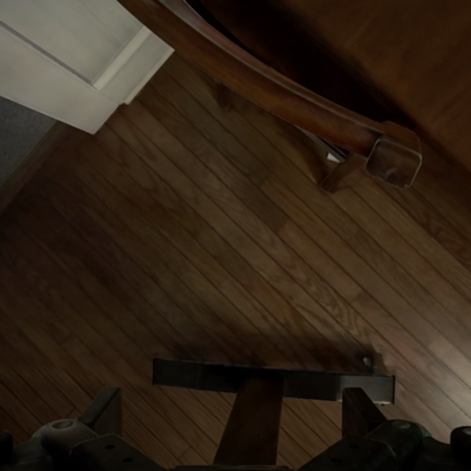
the spot at <196, 17> distance along gripper axis	8 inches.
approach-axis distance from the fingertips to the spot at <422, 73>	12 inches.
alignment offset from the gripper's centerline to the spot at <269, 87>	Right by 1 inch and up by 7 inches.
